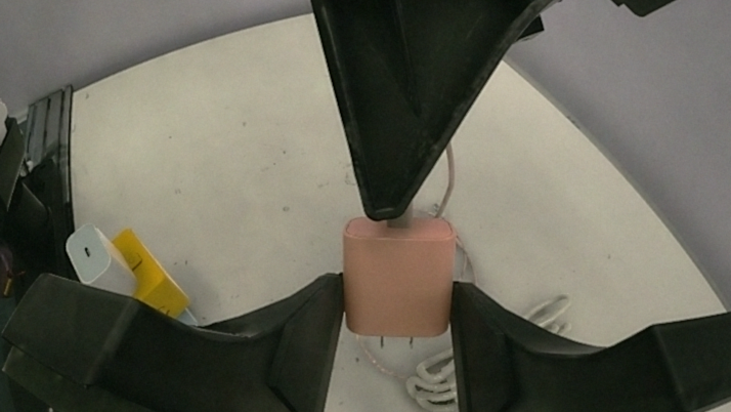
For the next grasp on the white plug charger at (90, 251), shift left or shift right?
Left, as far as I can tell.
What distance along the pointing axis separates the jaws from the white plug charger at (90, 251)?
Roughly 0.8 centimetres ahead of the tips.
